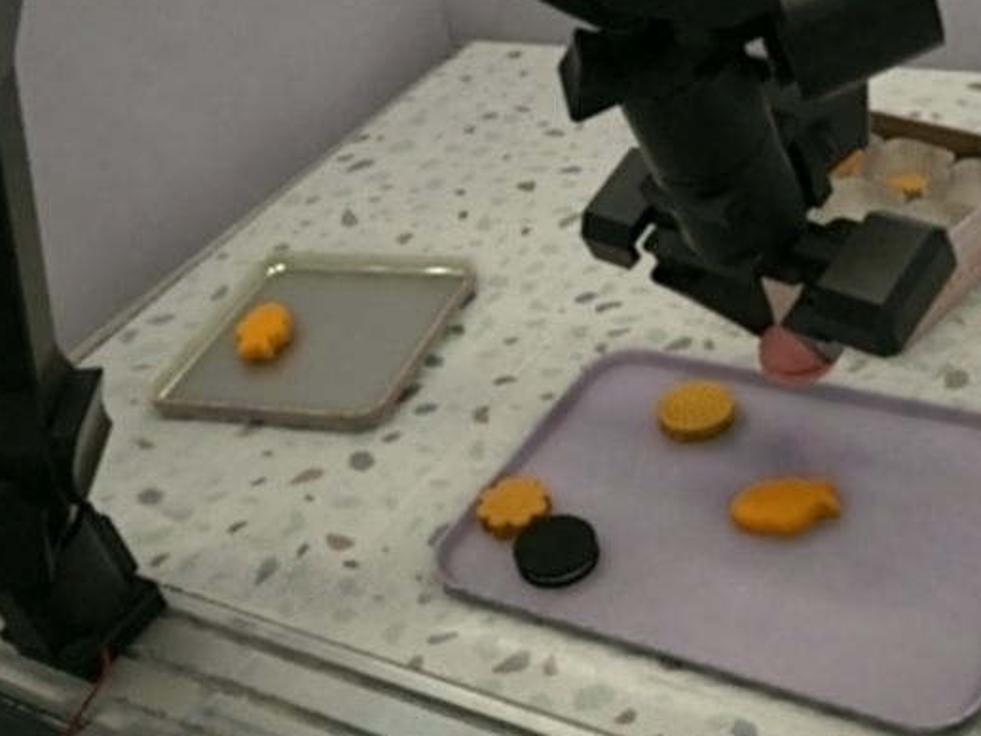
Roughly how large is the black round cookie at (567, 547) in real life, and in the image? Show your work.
Physical size ≈ 4.5 cm
Edges: (516, 565), (597, 538)
Size in pixels = √((597 - 516)² + (565 - 538)²) = 85 px
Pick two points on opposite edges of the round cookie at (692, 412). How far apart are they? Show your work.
Physical size ≈ 4.6 cm
Edges: (657, 412), (736, 412)
Size in pixels = 736 - 657 = 79 px
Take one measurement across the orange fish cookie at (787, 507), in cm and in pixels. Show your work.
Physical size ≈ 5.6 cm
Edges: (730, 517), (836, 500)
Size in pixels = √((836 - 730)² + (517 - 500)²) = 107 px
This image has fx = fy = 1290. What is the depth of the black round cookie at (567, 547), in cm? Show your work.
Depth = focal length × physical size / size in pixels = 1290 × 4.5 / 85 = 68.3 cm
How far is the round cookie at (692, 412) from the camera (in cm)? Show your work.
Depth = focal length × physical size / size in pixels = 1290 × 4.6 / 79 = 75.1 cm
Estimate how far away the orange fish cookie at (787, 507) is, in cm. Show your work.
Depth = focal length × physical size / size in pixels = 1290 × 5.6 / 107 = 67.5 cm
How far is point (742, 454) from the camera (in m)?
0.74
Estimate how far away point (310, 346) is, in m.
0.90
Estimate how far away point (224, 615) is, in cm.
71.2
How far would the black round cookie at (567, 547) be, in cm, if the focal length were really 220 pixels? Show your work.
Depth = focal length × physical size / size in pixels = 220 × 4.5 / 85 = 11.6 cm
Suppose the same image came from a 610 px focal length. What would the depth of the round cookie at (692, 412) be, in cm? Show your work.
Depth = focal length × physical size / size in pixels = 610 × 4.6 / 79 = 35.5 cm
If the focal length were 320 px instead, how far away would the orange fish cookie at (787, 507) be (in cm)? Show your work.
Depth = focal length × physical size / size in pixels = 320 × 5.6 / 107 = 16.7 cm
